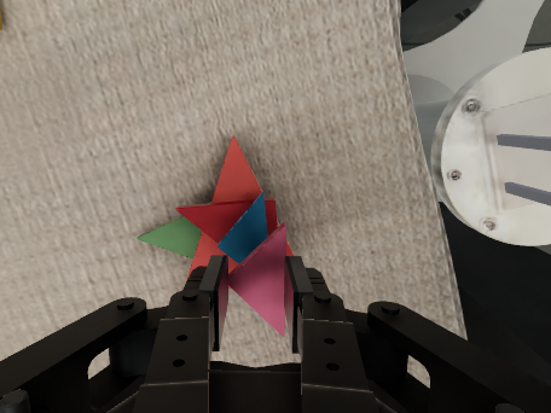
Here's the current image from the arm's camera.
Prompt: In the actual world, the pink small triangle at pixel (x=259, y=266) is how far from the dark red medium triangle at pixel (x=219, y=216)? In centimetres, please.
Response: ~4.2 centimetres

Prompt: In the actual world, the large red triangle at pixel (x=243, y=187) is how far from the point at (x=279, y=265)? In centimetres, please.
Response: ~5.1 centimetres

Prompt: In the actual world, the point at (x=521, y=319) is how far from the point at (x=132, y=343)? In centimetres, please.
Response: ~45.8 centimetres

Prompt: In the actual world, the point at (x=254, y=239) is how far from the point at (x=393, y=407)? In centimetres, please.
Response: ~9.7 centimetres

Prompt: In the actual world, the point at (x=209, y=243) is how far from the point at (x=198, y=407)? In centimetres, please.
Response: ~13.8 centimetres

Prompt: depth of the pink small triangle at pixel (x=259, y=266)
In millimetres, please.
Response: Close to 156 millimetres.

